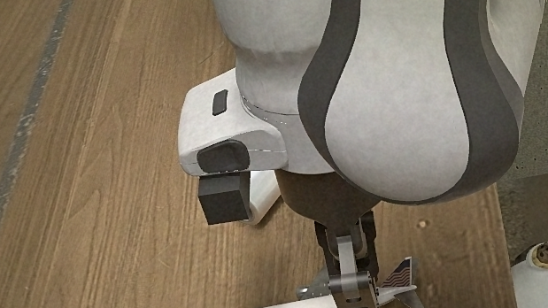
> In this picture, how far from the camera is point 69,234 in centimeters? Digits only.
86.8
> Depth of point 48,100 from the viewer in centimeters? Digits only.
104.3
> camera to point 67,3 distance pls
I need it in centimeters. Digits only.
119.3
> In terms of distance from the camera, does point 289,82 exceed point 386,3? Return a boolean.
True
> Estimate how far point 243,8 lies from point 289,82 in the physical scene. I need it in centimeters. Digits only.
5.1
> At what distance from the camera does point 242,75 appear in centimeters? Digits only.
54.1
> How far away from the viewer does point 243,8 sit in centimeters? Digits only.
48.9
